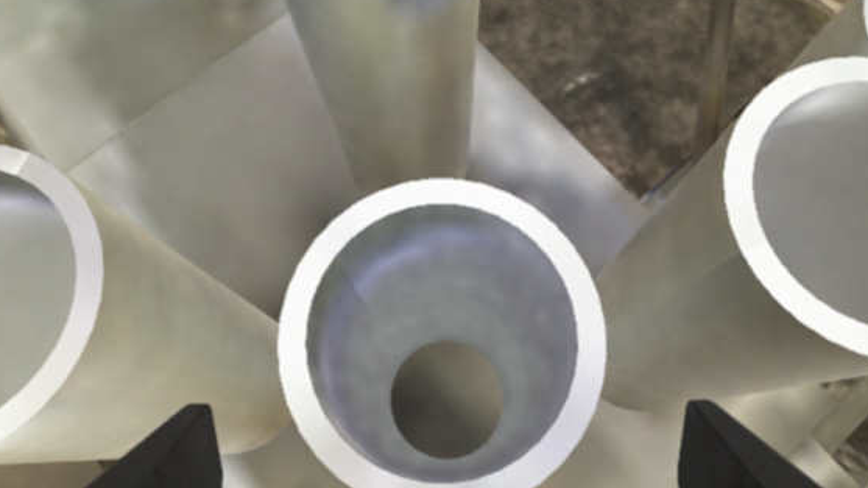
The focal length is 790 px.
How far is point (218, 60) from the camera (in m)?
0.31
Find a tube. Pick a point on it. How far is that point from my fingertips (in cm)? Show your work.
Where the fingertips would meet: at (447, 438), depth ≈ 10.4 cm
Tube: at (334, 325), depth ≈ 13.2 cm
Forward = object depth - fingertip depth = 13.2 - 10.4 = 2.8 cm
Right of the fingertips ≈ -1.8 cm
Down from the fingertips ≈ -0.8 cm
Total distance = √(forward² + right² + down²) = √(2.8² + (-1.8)² + (-0.8)²) = 3.4 cm
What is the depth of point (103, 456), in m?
0.15
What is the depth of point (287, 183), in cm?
29.3
